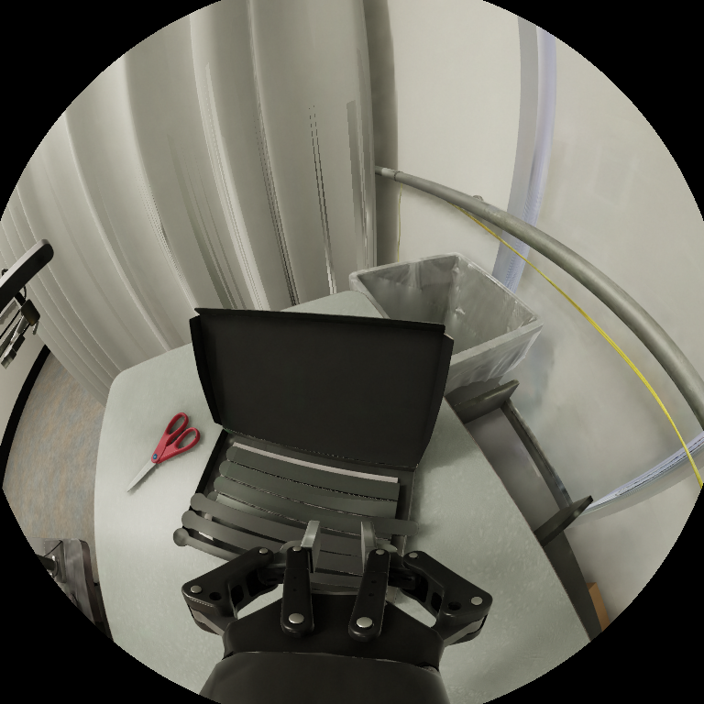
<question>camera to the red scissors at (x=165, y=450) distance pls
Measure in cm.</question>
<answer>~29.5 centimeters</answer>
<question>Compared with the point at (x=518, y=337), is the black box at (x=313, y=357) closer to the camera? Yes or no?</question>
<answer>yes</answer>
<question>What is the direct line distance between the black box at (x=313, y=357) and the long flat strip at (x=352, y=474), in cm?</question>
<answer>~14.8 centimeters</answer>
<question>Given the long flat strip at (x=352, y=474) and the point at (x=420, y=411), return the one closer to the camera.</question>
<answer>the point at (x=420, y=411)</answer>
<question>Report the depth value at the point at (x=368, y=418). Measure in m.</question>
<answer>~0.256 meters</answer>
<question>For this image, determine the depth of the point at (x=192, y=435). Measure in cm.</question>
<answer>~32.4 centimeters</answer>
